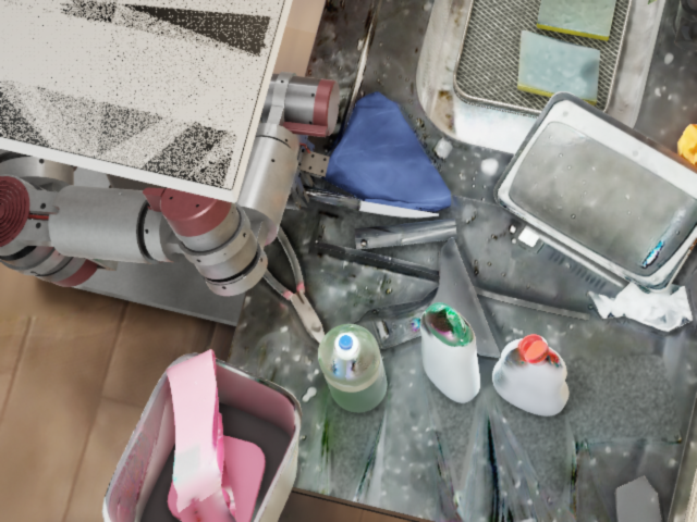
point (604, 384) compared to point (173, 250), nearer	point (173, 250)
point (127, 407) compared to the white bottle at (523, 387), nearer	the white bottle at (523, 387)
the dark handled pliers at (296, 299) compared to point (301, 64), nearer	the dark handled pliers at (296, 299)
point (71, 514) compared to point (613, 219), nearer	point (613, 219)
the black handled knife at (330, 196) distance to camera	11.2 ft
estimated depth of point (522, 138)	12.0 ft
